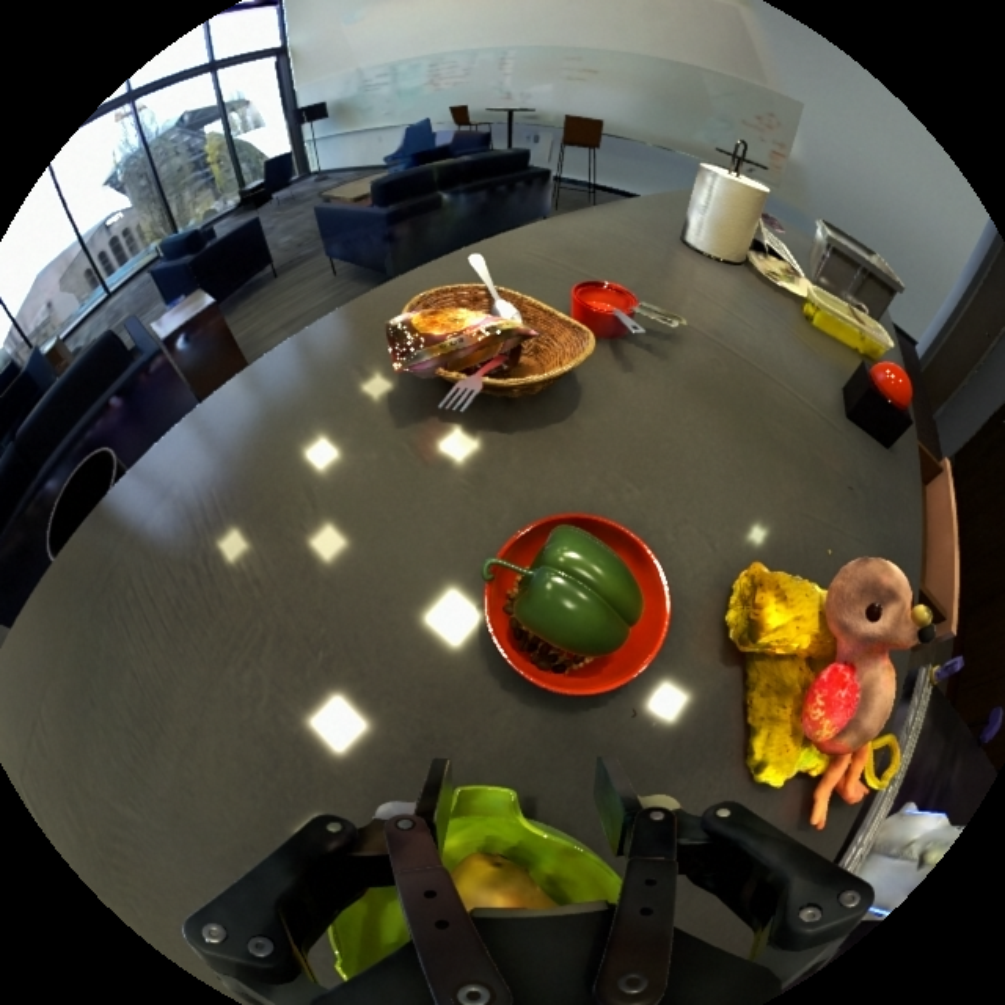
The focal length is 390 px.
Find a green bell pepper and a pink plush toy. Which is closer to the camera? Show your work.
Green bell pepper: at (572, 567), depth ≈ 22.8 cm
Pink plush toy: at (859, 698), depth ≈ 17.8 cm
Compare the depths: 17.8 < 22.8
Answer: pink plush toy
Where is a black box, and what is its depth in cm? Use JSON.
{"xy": [878, 402], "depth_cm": 38.6}
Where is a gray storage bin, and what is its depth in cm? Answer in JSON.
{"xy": [848, 280], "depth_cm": 64.8}
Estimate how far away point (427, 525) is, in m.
0.348
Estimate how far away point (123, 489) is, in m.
0.366
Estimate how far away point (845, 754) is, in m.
0.182
